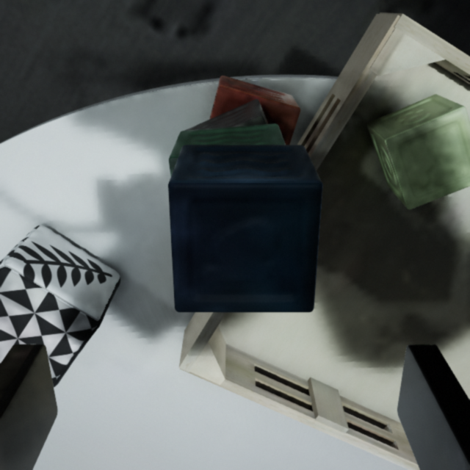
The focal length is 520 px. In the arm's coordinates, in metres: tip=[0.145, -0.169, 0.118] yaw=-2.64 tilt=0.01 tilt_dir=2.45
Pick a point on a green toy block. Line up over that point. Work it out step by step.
Green toy block: pixel (407, 153)
Going straight down, the gripper lands at: (229, 254)
Gap right in the picture ≈ 0.113 m
Gap up in the picture ≈ -0.005 m, ignoring height (the point only appears above the landing spot because of the viewpoint)
Picture right, in the arm's axes = (cos(yaw), sin(yaw)) = (cos(-2.64), sin(-2.64)) = (-0.877, -0.481)
Picture up, in the arm's axes = (-sin(yaw), cos(yaw)) = (0.481, -0.877)
Move = gap right × picture right + gap up × picture up = 0.113 × (-0.877, -0.481) + (-0.005) × (0.481, -0.877) = (-0.102, -0.050) m
Target = tip + move = (0.145, -0.169) + (-0.102, -0.050) = (0.043, -0.219) m
Distance to move = √((-0.102)² + (-0.050)²) = 0.114 m
Lined up to begin with (within 0.02 m)? 0.114 ≥ 0.02, so no
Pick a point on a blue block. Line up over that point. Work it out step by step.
Blue block: pixel (219, 220)
Going straight down, the gripper lands at: (229, 254)
Gap right in the picture ≈ -0.003 m
Gap up in the picture ≈ 0.013 m
Picture right, in the arm's axes = (cos(yaw), sin(yaw)) = (cos(-2.64), sin(-2.64)) = (-0.877, -0.481)
Picture up, in the arm's axes = (-sin(yaw), cos(yaw)) = (0.481, -0.877)
Move = gap right × picture right + gap up × picture up = -0.003 × (-0.877, -0.481) + 0.013 × (0.481, -0.877) = (0.009, -0.010) m
Target = tip + move = (0.145, -0.169) + (0.009, -0.010) = (0.154, -0.179) m
Distance to move = √(0.009² + (-0.010)²) = 0.013 m
Lined up to begin with (within 0.02 m)? 0.013 < 0.02, so yes
